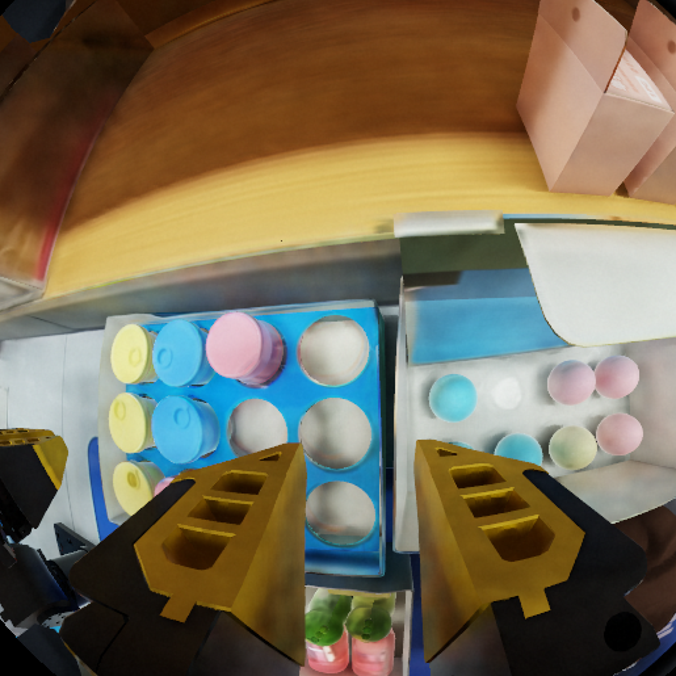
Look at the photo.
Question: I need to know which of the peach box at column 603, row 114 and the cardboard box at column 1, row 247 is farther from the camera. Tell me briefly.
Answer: The cardboard box, by depth.

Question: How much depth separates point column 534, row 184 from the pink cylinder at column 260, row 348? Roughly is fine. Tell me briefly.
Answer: About 8 centimeters.

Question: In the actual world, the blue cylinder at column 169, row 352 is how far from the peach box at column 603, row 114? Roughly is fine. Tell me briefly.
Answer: Approximately 26 centimeters.

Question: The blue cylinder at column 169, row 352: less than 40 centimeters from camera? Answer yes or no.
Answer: yes

